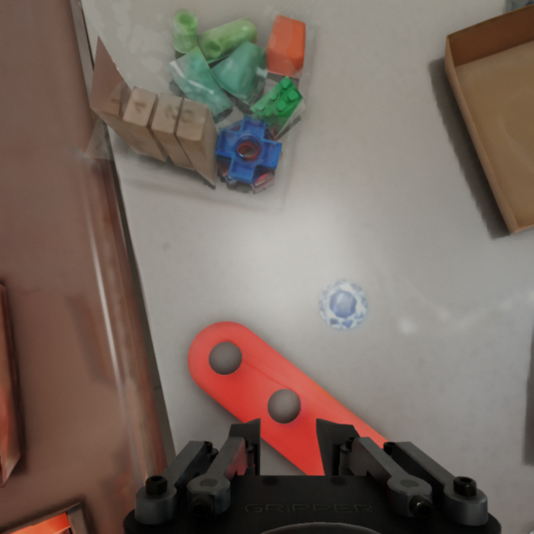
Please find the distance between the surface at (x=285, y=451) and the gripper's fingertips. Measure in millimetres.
Approx. 83 millimetres.
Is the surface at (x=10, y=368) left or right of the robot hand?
Left.
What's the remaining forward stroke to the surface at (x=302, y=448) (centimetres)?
Approx. 7.1 centimetres.
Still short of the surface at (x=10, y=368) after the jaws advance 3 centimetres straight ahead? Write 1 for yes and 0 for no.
1
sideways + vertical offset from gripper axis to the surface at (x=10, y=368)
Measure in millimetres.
Left: 177 millimetres; up: 15 millimetres.
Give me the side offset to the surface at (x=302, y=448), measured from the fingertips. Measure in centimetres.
Right: 1.3 centimetres.
